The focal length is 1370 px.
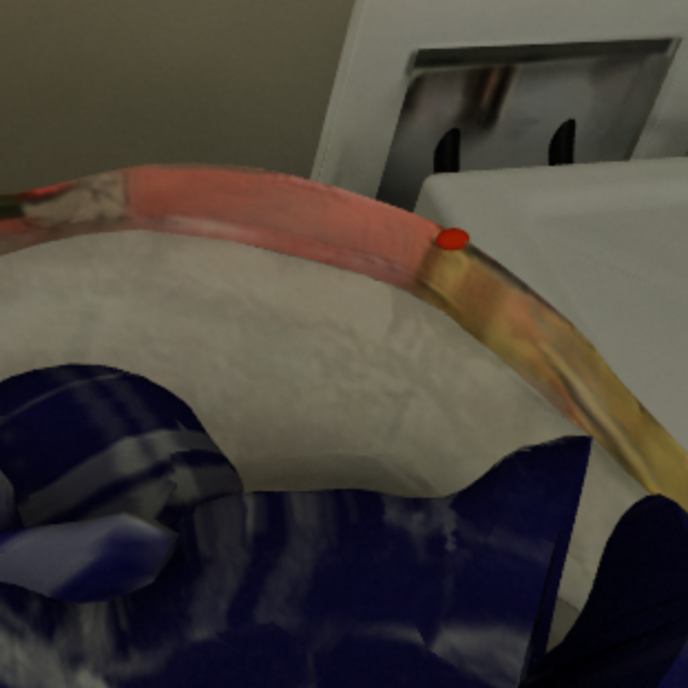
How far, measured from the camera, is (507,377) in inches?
18.37

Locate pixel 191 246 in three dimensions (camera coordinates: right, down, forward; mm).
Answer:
(-50, -31, 451)

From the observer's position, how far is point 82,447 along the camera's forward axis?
31.5 cm

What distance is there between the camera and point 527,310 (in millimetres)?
456

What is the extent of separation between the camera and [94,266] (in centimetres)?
43.7

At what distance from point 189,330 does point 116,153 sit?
412 mm

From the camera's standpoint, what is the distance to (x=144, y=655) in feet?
0.563

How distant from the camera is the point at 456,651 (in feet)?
0.566

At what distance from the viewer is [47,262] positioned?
1.427ft

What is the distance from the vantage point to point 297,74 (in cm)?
83.4

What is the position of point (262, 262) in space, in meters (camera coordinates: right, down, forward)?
(-0.027, -0.026, 0.456)

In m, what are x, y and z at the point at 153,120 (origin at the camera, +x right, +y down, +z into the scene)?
(-0.112, -0.130, 0.816)

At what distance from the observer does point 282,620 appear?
17.7 cm
